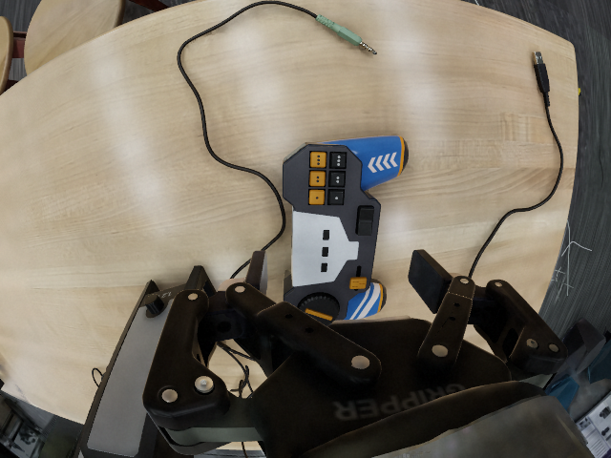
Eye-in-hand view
Input: How much space is there between your fingertips and the green audio jack at column 352, row 40?
Output: around 0.150 m
Input: I need the approach-axis distance from the fingertips to the black usb plug at column 537, row 60.
Output: around 0.049 m
Input: how far to strafe and how far to raise or lower to aim at the black usb plug at column 537, row 60
Output: right: 0.211 m; up: 0.169 m
Input: In gripper-forward terms, how far away is the black cable at column 282, row 210 from the tips?
Output: around 0.043 m
